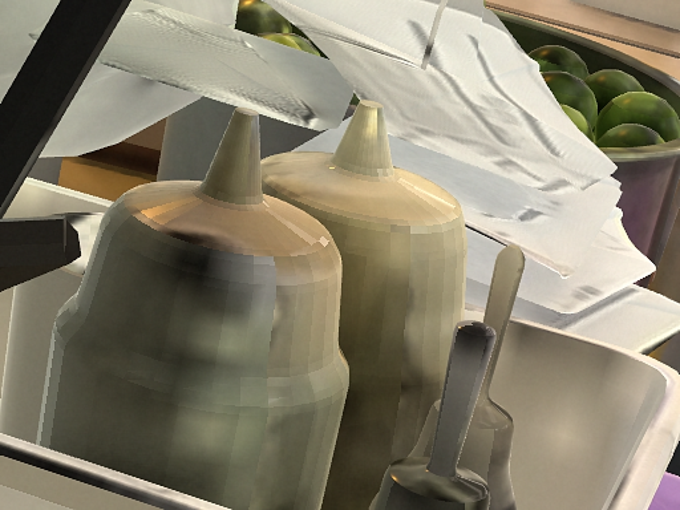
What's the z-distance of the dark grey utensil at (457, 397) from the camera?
around 52.7 cm
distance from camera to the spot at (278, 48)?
around 71.3 cm
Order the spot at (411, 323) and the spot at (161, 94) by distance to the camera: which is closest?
the spot at (411, 323)
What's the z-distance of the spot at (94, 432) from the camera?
around 53.8 cm
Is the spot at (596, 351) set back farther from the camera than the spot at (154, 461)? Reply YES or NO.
YES
